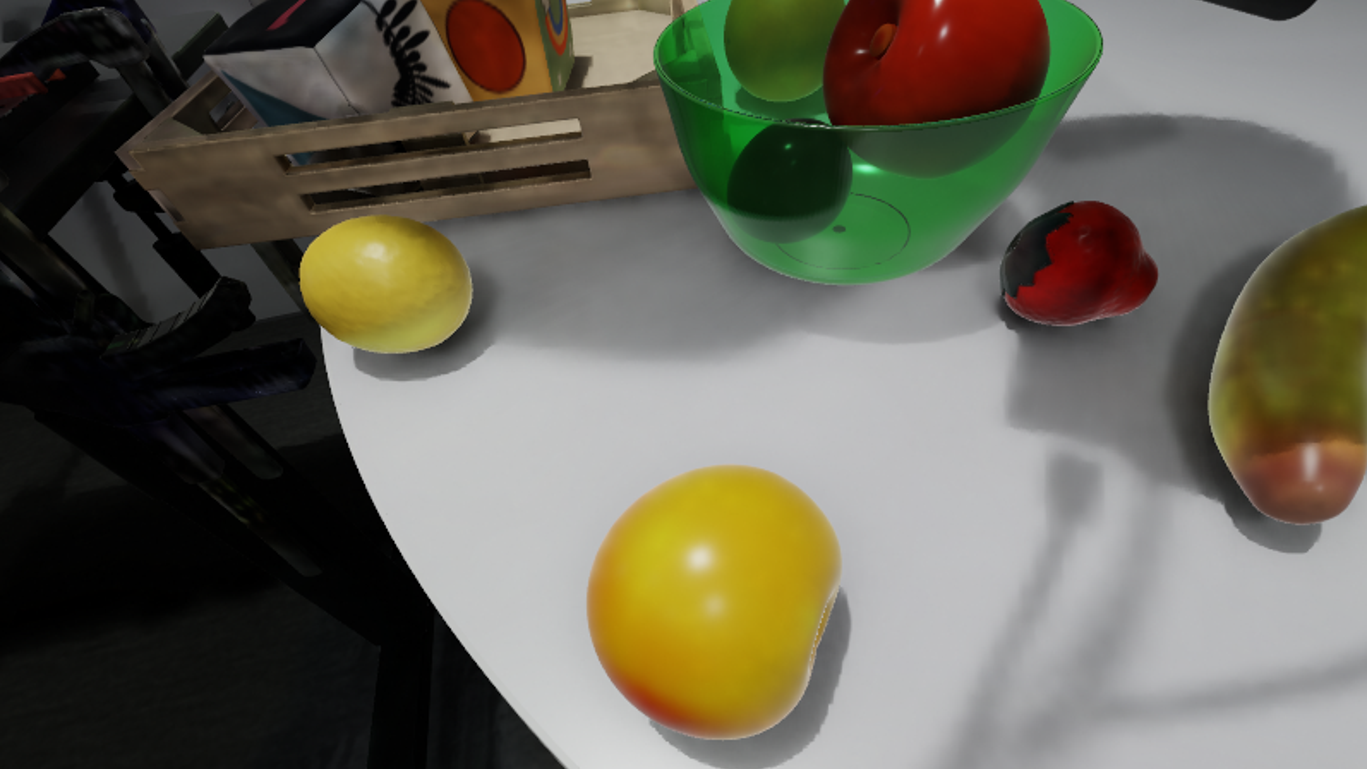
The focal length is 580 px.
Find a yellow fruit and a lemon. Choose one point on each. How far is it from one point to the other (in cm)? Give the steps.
Yellow fruit: pixel (695, 574), depth ≈ 11.2 cm
Lemon: pixel (415, 287), depth ≈ 20.9 cm
Offset in the image plane ≈ 12.5 cm
Depth offset = 20.9 - 11.2 = 9.7 cm
Distance = √(offset in the image plane² + depth offset²) = √(12.5² + 9.7²) = 15.8 cm
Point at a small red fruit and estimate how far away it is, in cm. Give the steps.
Pixel: (1055, 253)
Opposite edges: (1062, 204), (1087, 320)
Apparent size = √((1087 - 1062)² + (320 - 204)²) = 119 px
Actual size ≈ 4.1 cm
Distance from the camera = focal length × actual size / apparent size = 580 × 4.1 / 119 = 20.0 cm
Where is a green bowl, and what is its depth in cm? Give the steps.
Pixel: (860, 225)
Opposite edges: (674, 127), (1057, 127)
Apparent size = 1057 - 674 = 383 px
Actual size ≈ 12.1 cm
Distance from the camera = focal length × actual size / apparent size = 580 × 12.1 / 383 = 18.3 cm
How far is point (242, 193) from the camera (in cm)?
28.9
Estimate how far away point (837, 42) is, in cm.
22.2
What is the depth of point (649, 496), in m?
0.131
